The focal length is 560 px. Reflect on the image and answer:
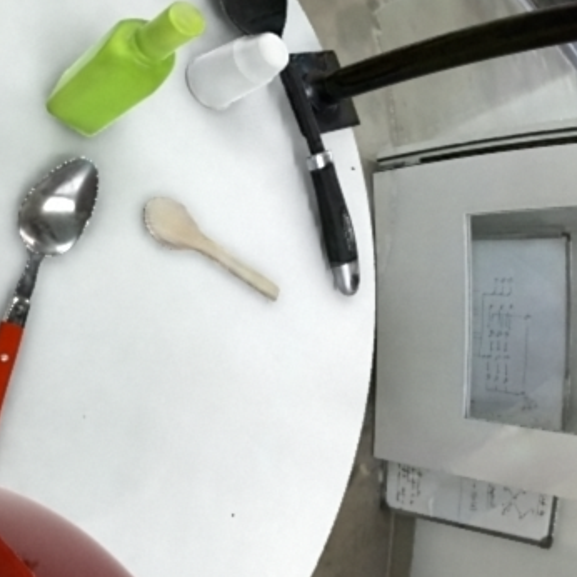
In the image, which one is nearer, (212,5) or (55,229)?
(55,229)

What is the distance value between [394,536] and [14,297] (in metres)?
1.83

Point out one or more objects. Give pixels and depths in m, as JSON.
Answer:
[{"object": "green bottle", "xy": [135, 55], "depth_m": 0.266}, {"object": "wooden utensil", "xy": [159, 217], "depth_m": 0.370}]

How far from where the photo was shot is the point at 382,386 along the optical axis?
1.73m

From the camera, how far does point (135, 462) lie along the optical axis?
1.133 feet

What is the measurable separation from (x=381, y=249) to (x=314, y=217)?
4.294ft

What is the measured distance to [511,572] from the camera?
1491mm

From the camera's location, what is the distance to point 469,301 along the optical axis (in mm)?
1558

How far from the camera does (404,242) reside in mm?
1703

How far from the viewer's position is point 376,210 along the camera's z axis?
1.78 meters

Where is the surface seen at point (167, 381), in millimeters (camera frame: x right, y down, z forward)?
(-82, 62, 368)

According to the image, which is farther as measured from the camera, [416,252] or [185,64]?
[416,252]

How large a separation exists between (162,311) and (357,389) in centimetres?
22.2

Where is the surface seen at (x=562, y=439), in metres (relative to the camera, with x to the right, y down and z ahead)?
(0.723, 0.347, 1.306)

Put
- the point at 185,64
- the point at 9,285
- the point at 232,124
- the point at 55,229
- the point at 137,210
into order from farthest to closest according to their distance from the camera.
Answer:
1. the point at 232,124
2. the point at 185,64
3. the point at 137,210
4. the point at 55,229
5. the point at 9,285

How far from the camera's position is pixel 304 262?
0.47m

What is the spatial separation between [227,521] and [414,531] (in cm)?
158.0

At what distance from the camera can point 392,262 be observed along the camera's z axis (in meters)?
1.73
